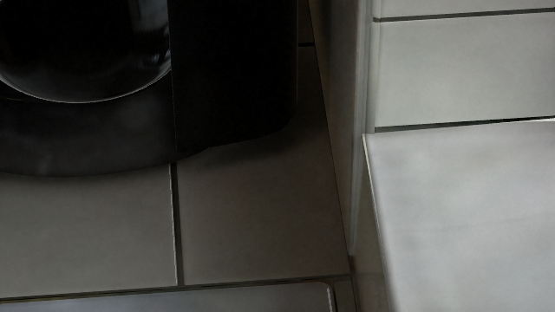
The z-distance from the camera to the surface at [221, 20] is thirty-two inches.
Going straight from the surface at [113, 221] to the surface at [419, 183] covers seven inches.
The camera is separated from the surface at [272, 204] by thirty-four inches.
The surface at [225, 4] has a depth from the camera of thirty-one inches.
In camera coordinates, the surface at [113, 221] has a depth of thirty-four inches.
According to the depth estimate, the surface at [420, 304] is twenty-eight inches from the camera.
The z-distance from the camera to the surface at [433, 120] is thirty inches.
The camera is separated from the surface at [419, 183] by twenty-nine inches.
